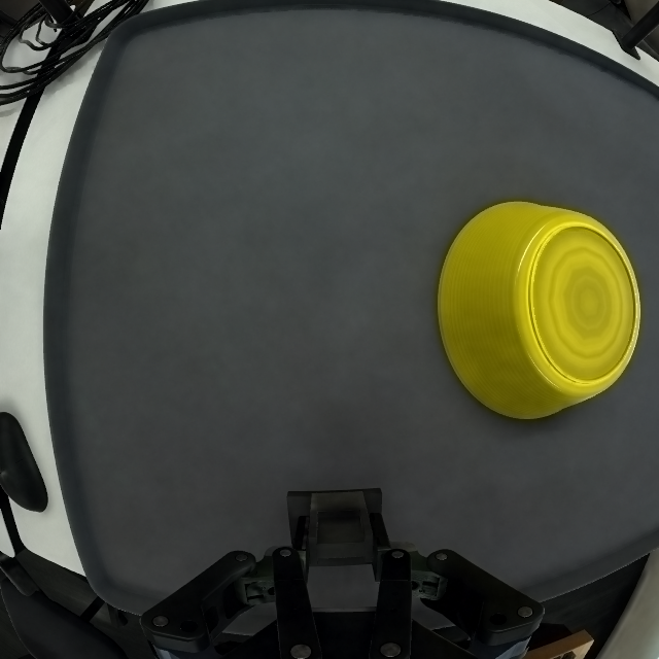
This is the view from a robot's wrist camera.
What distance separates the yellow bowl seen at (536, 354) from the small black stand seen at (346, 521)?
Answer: From the yellow bowl seen at (536, 354) to the small black stand seen at (346, 521) it is 143 mm.
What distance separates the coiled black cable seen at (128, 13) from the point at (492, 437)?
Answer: From the coiled black cable seen at (128, 13) to the point at (492, 437) it is 589 mm.
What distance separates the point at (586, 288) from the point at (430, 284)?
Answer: From the point at (586, 288) to the point at (430, 284) it is 111 mm.
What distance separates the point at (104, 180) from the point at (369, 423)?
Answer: From the point at (104, 180) to the point at (369, 423) it is 302 mm.
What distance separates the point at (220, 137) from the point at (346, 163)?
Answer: From the point at (220, 137) to the point at (346, 163) it is 106 mm.
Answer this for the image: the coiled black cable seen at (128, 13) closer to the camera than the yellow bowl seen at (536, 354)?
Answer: no
